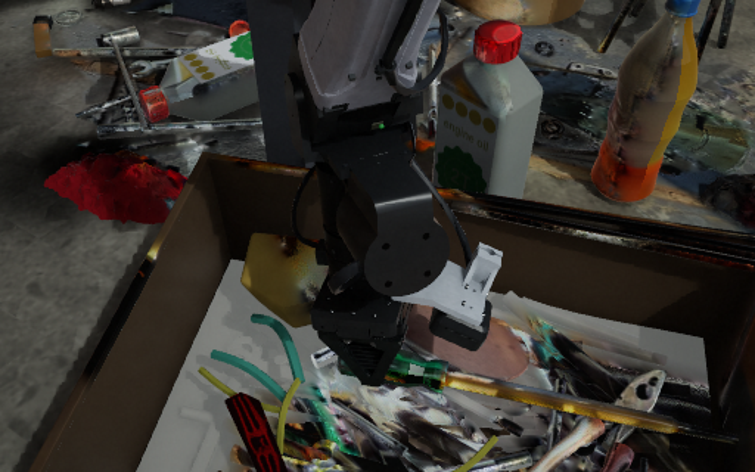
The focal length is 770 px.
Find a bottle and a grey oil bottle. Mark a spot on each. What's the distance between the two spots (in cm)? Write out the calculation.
Bottle: pixel (630, 154), depth ≈ 80.3 cm
Grey oil bottle: pixel (506, 95), depth ≈ 69.0 cm
Gap across the image ≈ 15.4 cm
Depth gap = 80.3 - 69.0 = 11.3 cm
Straight-line distance = √(gap across the image² + depth gap²) = √(15.4² + 11.3²) = 19.1 cm
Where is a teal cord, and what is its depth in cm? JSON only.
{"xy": [257, 317], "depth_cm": 66.1}
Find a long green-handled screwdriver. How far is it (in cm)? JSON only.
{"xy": [400, 370], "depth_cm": 62.5}
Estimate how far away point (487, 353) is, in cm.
66.0
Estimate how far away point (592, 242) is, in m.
0.671
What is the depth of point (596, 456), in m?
0.633
